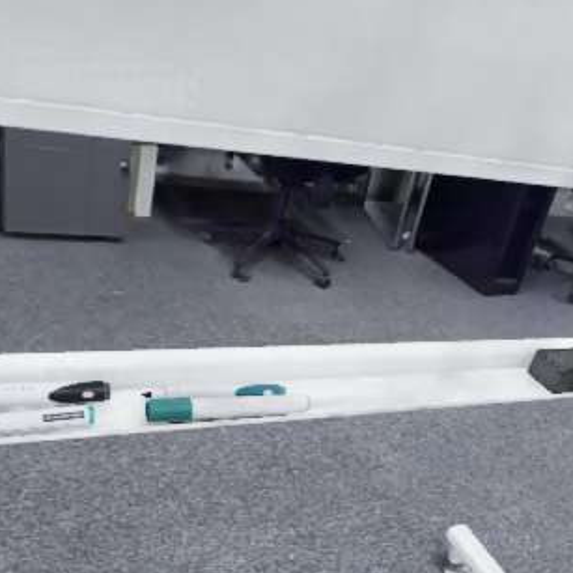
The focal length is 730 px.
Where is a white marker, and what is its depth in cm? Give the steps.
Pixel: (264, 405)
Endpoints: (192, 408), (309, 402)
Span in the image = √((309 - 192)² + (408 - 402)²) = 117 px
Actual span ≈ 10.4 cm
Distance = focal length × actual span / span in the image = 730 × 10.4 / 117 = 64.9 cm
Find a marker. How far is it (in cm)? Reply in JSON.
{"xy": [99, 389], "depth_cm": 59.0}
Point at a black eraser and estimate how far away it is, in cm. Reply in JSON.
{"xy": [568, 366], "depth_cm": 80.7}
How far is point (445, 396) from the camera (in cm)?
74.6
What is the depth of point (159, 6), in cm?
48.3
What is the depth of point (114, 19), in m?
0.475
